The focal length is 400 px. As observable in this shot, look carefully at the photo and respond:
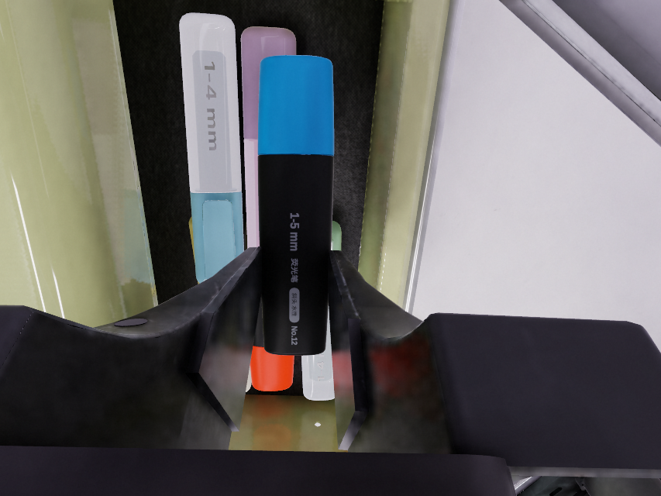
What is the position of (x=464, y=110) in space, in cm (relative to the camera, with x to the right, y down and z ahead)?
(9.2, -9.4, 28.0)

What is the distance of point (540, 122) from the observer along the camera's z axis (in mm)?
286

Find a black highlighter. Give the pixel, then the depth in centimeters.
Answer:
(281, 215), 13.9 centimeters

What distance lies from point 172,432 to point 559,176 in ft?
1.037

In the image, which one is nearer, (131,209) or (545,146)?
(131,209)

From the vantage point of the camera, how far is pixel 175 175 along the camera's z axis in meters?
0.203

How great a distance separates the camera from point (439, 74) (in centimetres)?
14.0

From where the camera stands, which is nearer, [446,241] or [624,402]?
[624,402]

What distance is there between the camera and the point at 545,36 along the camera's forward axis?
0.277 metres

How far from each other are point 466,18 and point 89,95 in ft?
0.780

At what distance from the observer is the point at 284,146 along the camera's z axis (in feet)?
0.444

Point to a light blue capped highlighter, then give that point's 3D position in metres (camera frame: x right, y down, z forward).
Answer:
(197, 31), at (-0.054, -0.088, 0.161)

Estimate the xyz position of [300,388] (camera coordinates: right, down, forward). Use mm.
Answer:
(-20, 94, 267)

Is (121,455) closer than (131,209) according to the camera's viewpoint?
Yes

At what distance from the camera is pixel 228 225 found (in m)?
0.180

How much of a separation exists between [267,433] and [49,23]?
0.737ft

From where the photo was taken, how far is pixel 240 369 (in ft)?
0.382

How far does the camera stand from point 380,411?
0.204 ft

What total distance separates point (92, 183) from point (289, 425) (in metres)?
0.194
